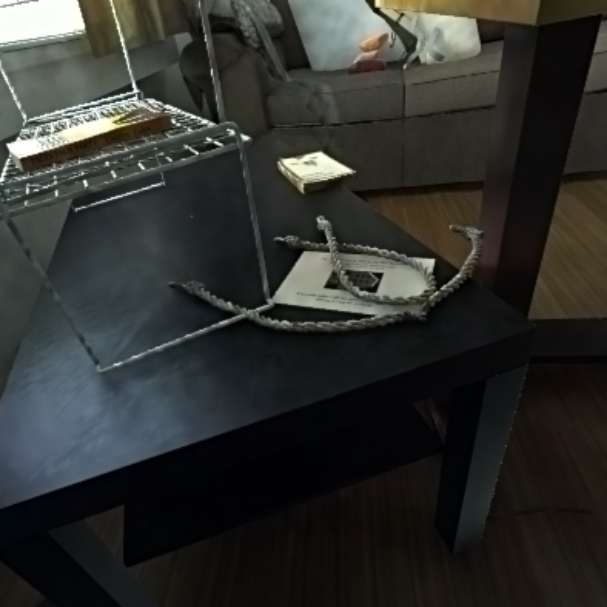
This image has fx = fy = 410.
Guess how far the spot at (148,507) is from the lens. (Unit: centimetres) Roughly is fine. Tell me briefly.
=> Roughly 55cm from the viewpoint.
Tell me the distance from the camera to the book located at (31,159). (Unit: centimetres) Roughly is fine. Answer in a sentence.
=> I'd say 43cm.
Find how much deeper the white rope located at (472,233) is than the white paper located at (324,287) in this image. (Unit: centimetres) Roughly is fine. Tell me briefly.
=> 8cm, approximately.
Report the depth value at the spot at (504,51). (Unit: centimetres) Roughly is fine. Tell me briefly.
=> Around 69cm.
